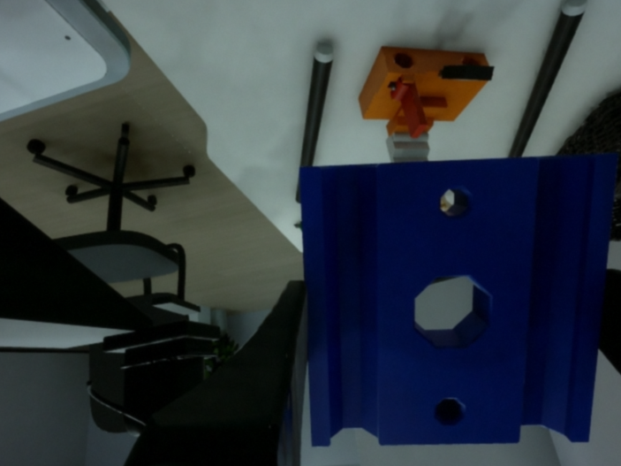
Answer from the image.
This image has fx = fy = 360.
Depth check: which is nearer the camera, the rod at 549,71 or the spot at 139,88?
Going with the rod at 549,71.
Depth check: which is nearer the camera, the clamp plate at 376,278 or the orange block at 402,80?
Going with the clamp plate.
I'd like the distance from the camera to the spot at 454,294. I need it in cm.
Roughly 148.9 cm.
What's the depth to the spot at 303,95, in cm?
I'd say 31.4 cm.
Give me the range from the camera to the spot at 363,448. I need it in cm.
139.4 cm.
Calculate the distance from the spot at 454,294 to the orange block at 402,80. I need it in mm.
My estimate is 1378 mm.
